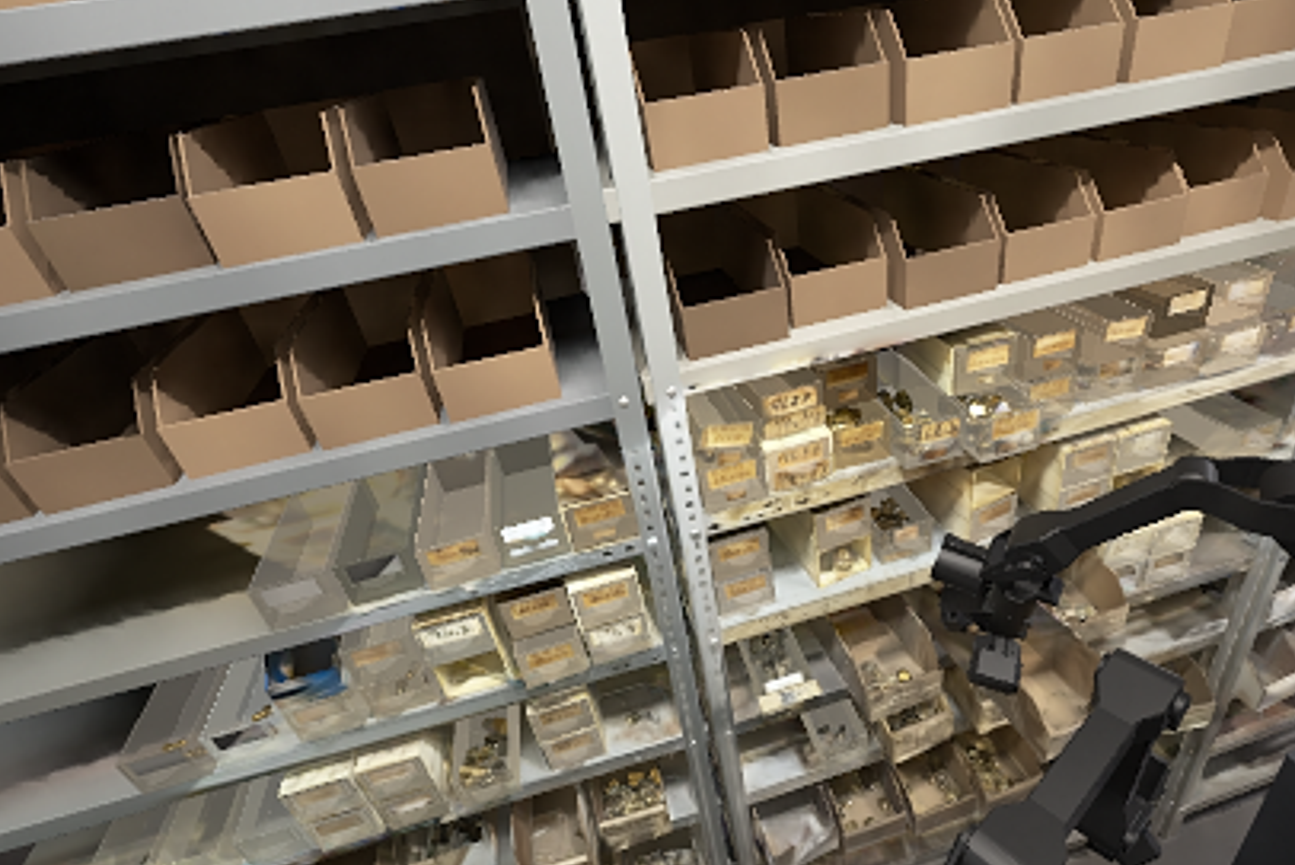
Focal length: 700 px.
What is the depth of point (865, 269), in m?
0.823
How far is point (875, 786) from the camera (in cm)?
140.2
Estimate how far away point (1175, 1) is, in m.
0.826
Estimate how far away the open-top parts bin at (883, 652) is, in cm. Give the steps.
Physical size ≈ 15.9 cm
Edge pixels: (838, 672), (930, 633)
Apparent size = sqrt((930 - 838)^2 + (672 - 633)^2) = 100 px
Distance from the camera = focal length * physical size / apparent size = 700 * 15.9 / 100 = 111.3 cm
